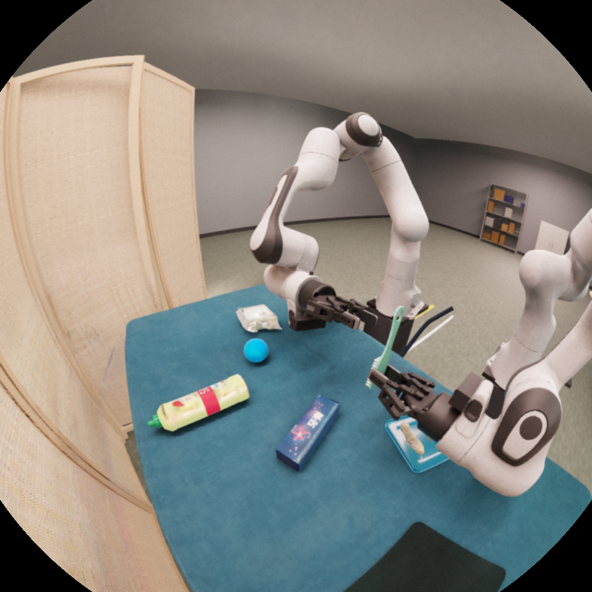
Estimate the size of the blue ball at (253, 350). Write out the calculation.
True size ≈ 6.2 cm
Endpoints: (243, 350), (268, 350)
Size in the image = 268 − 243 = 25 px
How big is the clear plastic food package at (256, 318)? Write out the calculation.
True size ≈ 11.9 cm
Endpoints: (239, 320), (276, 316)
Size in the image = √((276 − 239)² + (320 − 316)²) = 37 px
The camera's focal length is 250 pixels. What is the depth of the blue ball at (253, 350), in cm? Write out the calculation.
Distance = focal length × true size ÷ size in the image = 250 × 6.2 ÷ 25 = 62.0 cm
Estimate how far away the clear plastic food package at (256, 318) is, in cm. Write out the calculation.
Distance = focal length × true size ÷ size in the image = 250 × 11.9 ÷ 37 = 80.4 cm
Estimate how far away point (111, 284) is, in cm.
78.8
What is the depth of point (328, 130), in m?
0.564
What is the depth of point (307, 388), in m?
0.561
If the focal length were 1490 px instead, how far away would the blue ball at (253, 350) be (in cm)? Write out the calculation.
Distance = focal length × true size ÷ size in the image = 1490 × 6.2 ÷ 25 = 369.5 cm
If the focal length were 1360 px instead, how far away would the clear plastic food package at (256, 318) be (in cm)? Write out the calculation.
Distance = focal length × true size ÷ size in the image = 1360 × 11.9 ÷ 37 = 437.4 cm
